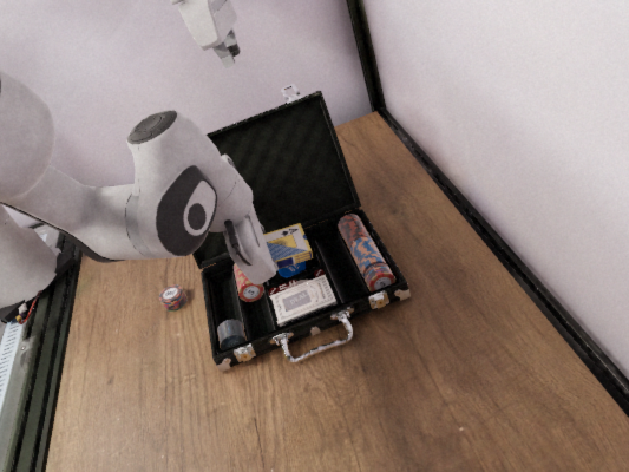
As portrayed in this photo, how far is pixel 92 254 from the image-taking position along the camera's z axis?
715 millimetres

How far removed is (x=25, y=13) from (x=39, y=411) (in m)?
0.742

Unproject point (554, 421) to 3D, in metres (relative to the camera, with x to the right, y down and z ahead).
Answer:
(0.265, 0.205, 0.627)

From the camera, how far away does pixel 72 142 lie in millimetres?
1243

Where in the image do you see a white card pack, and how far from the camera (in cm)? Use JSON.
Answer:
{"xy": [277, 303], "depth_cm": 85.2}

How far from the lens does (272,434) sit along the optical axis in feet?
2.341

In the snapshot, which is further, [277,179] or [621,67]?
[277,179]

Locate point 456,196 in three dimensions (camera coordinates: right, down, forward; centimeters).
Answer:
(25.2, -7.1, 101.0)

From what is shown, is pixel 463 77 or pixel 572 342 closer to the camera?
pixel 572 342

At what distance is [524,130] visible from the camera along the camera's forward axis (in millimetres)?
692

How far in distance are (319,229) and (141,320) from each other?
339 mm

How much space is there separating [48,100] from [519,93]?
3.140 ft

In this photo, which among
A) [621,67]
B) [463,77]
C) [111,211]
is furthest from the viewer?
[463,77]

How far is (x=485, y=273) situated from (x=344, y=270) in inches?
8.50

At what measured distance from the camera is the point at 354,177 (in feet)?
3.633

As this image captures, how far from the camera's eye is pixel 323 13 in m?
1.215

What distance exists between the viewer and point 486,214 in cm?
93.9

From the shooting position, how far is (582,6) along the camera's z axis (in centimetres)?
49.5
